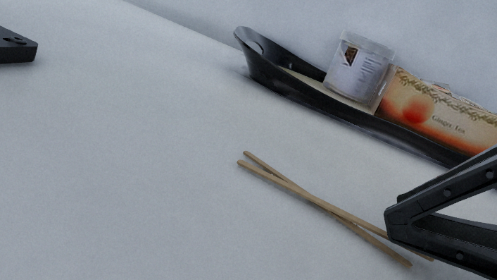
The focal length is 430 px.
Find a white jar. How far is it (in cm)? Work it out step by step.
Position in the image: (350, 68)
Edge pixels: (331, 62), (378, 83)
Apparent size = sqrt((378 - 331)**2 + (83 - 62)**2) = 51 px
Real size ~ 8.0 cm
Depth = focal length * real size / apparent size = 430 * 8.0 / 51 = 67.5 cm
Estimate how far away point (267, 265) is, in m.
0.156
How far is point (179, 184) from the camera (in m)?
0.188
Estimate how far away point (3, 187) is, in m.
0.138
